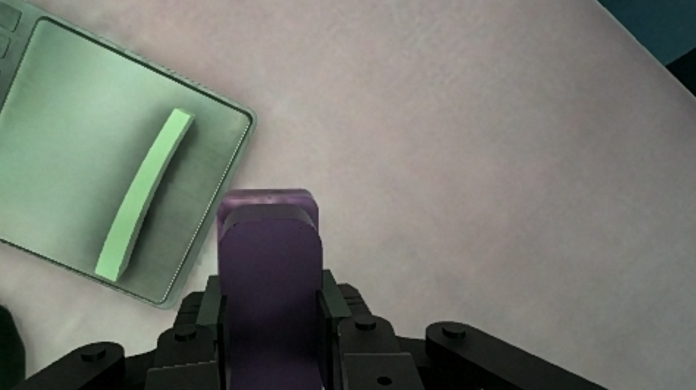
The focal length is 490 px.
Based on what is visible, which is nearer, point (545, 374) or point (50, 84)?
point (545, 374)

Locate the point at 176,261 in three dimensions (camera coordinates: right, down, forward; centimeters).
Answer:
(-7.8, 3.0, 21.8)

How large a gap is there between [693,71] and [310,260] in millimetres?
606

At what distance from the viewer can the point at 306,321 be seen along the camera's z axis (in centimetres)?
13.8

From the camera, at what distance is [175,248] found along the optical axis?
21.6cm

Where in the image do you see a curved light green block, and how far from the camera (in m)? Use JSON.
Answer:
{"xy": [141, 194], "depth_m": 0.190}

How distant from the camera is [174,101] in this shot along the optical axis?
20.4 centimetres

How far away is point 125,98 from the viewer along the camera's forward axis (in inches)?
7.86

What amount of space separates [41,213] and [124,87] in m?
0.07

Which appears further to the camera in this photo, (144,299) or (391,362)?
(144,299)

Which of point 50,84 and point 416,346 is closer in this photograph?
point 416,346

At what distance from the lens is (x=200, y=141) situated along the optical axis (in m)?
0.21

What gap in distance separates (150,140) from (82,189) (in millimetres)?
37

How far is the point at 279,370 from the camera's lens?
0.458 ft

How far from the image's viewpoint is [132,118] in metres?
0.20

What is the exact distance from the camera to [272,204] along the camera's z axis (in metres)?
0.15

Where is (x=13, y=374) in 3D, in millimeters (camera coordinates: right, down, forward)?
(-149, 80, 207)

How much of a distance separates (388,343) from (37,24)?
190 millimetres
